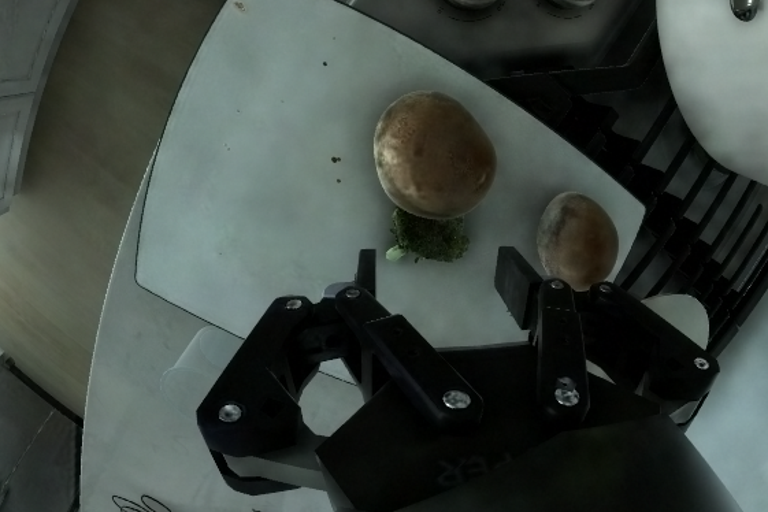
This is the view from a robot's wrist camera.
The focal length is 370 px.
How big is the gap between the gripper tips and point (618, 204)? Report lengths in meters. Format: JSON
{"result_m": 0.138}
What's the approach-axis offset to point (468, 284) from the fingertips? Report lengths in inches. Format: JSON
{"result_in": 1.7}
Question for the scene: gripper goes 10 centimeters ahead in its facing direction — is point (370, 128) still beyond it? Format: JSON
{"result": false}
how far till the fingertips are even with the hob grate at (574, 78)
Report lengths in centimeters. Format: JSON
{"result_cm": 5.1}
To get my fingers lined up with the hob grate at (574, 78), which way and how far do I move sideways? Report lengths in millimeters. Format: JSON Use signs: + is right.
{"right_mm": 91}
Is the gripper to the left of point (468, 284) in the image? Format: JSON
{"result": true}
